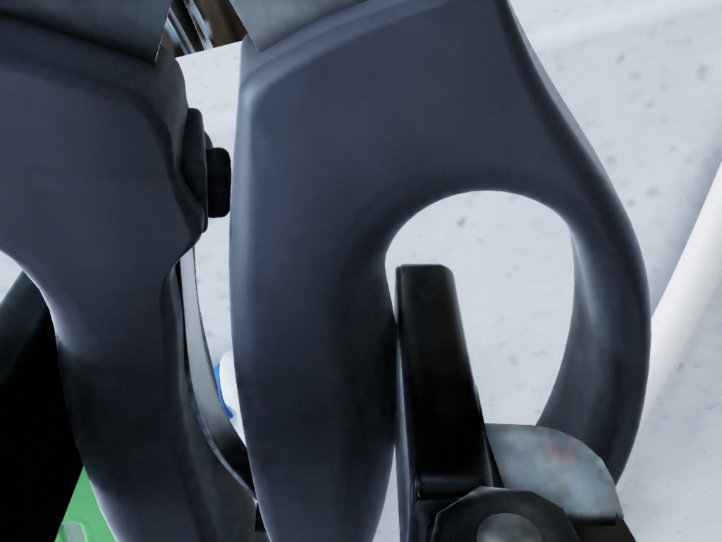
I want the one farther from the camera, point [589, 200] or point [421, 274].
point [421, 274]

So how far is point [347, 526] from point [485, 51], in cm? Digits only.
6.5

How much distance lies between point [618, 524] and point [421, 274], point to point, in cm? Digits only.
3.7

